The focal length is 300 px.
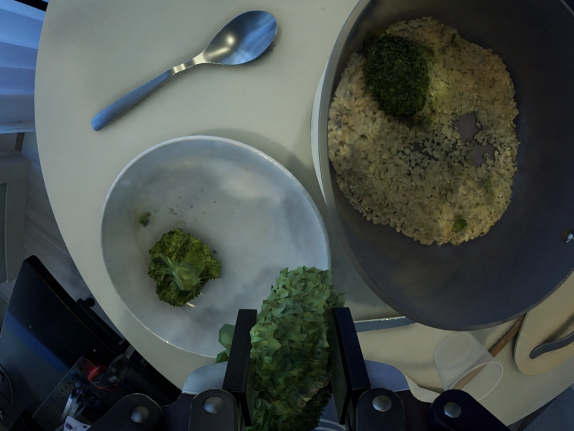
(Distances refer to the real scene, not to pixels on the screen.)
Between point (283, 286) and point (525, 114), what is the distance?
0.798 feet

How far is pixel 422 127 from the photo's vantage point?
0.654ft

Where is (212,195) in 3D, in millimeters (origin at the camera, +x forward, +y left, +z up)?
(233, 60, 16)

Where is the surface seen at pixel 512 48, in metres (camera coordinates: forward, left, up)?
(0.151, -0.169, 0.125)

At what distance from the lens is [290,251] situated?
239mm

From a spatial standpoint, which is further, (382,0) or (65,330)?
(65,330)

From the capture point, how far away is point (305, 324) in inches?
3.63

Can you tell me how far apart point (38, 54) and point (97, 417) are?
20.18 inches

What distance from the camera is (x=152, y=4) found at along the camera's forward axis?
194 millimetres

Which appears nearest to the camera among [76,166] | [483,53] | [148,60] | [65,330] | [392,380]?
[392,380]

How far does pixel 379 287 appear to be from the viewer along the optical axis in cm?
12.7

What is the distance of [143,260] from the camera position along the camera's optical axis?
0.240 meters

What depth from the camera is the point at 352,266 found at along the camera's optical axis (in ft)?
0.843

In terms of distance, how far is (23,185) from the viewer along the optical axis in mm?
1014

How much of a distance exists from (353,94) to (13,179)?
1.489 m

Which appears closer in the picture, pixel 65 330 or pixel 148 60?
pixel 148 60

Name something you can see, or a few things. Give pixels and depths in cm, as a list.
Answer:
- silver spoon (244, 33): 19.8 cm
- broccoli (182, 275): 19.6 cm
- clear plastic cup (468, 367): 22.4 cm
- wooden-handled spatula (513, 331): 27.2 cm

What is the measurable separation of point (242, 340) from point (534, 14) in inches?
9.09
